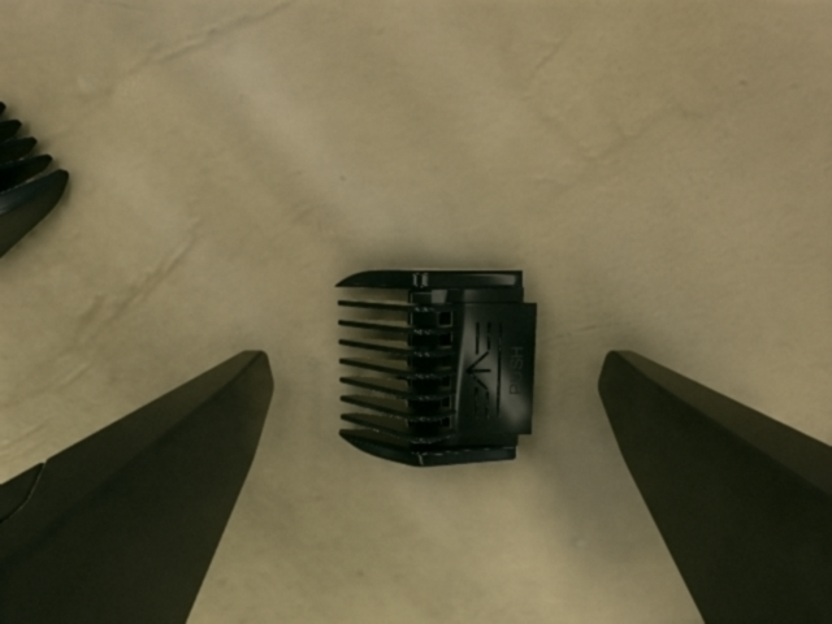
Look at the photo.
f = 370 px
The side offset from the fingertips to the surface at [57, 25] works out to 4 inches to the left.
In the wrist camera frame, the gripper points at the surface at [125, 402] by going down.
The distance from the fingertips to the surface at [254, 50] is 3 inches.
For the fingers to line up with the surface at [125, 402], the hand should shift 3 inches to the left.
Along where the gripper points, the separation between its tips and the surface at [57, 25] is 2 inches.
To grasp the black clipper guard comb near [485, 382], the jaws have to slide right.
